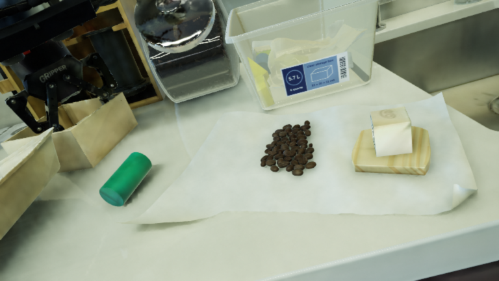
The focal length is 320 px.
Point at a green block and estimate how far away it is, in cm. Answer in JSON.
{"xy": [117, 190], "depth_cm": 33.1}
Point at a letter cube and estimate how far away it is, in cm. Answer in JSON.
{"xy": [392, 123], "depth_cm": 26.2}
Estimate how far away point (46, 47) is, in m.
0.43
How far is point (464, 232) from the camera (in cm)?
20.8
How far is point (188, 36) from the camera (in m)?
0.49
